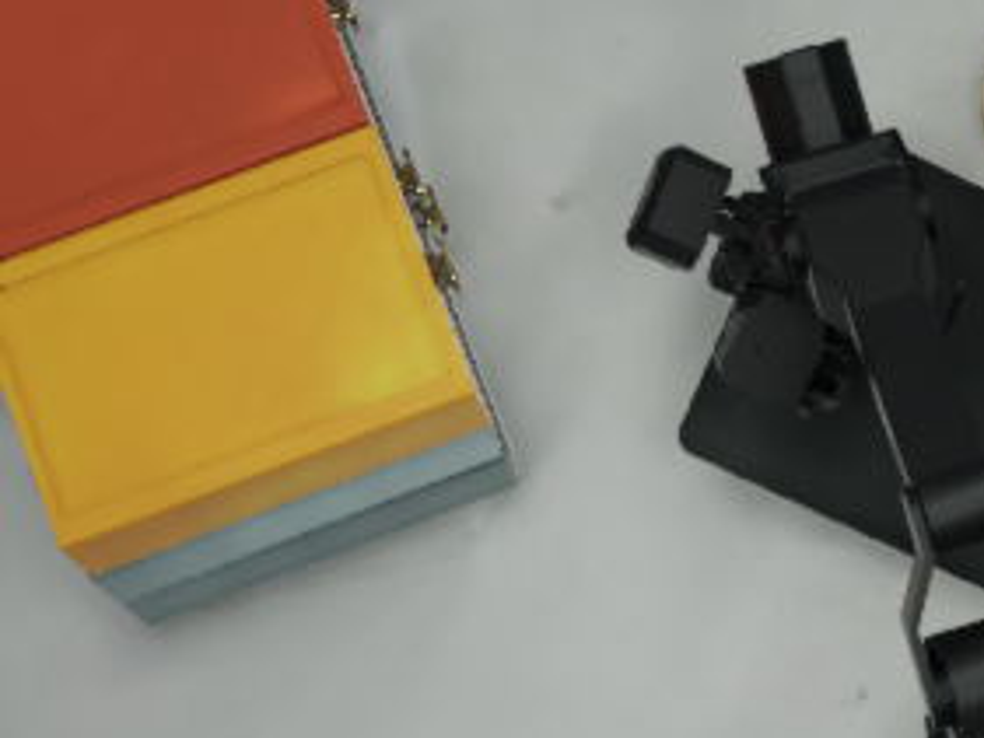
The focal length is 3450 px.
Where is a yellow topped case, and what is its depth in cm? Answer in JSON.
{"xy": [320, 372], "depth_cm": 186.0}
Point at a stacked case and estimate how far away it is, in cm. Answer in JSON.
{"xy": [278, 519], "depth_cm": 194.6}
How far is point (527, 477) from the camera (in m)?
2.087
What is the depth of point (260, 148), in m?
1.885
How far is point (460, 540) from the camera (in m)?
2.079
